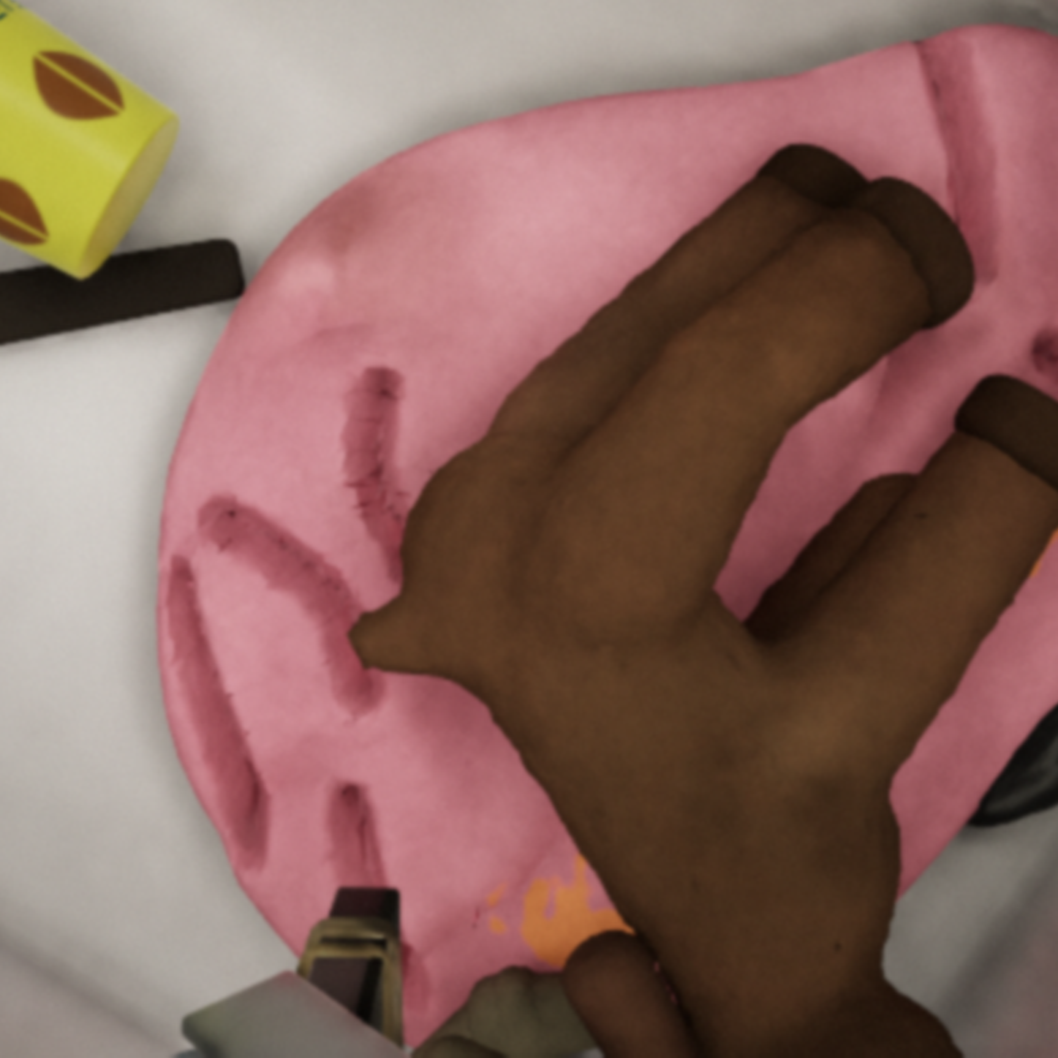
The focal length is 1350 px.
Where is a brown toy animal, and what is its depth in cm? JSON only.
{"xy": [591, 607], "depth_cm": 20.4}
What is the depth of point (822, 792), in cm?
21.4
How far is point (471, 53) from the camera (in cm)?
27.0
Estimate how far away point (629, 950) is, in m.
0.218
